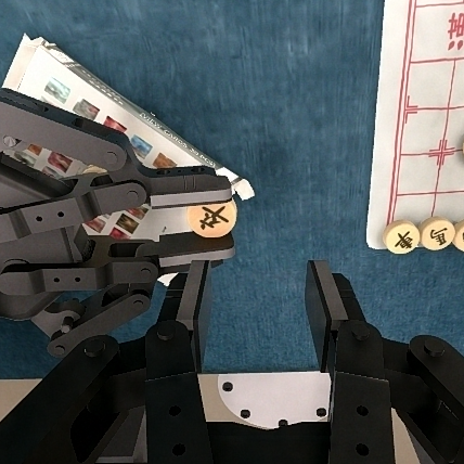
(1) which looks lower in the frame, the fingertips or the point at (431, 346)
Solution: In the frame, the point at (431, 346) appears lower than the fingertips.
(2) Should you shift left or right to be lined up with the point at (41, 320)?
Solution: The side of the gripper that the point at (41, 320) is on is the left.
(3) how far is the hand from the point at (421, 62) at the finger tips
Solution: Measured at the fingertips, my distance to the point at (421, 62) is 19.1 centimetres.
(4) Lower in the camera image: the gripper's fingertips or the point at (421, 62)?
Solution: The gripper's fingertips are lower in the camera image.
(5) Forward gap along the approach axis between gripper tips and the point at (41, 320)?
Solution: The gripper's remaining advance to be level with the point at (41, 320) is 3.5 centimetres.
